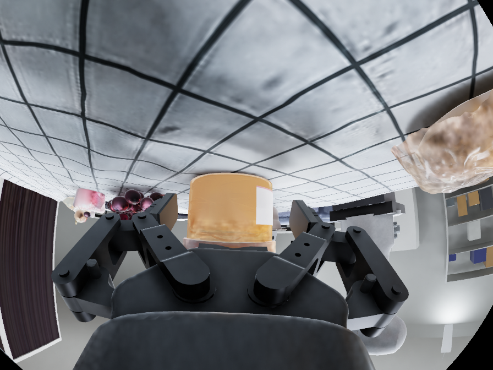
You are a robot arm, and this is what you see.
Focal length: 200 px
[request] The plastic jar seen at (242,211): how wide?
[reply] 7.2 cm
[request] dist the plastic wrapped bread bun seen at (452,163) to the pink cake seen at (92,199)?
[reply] 42.4 cm
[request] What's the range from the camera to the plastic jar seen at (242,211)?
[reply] 15.2 cm
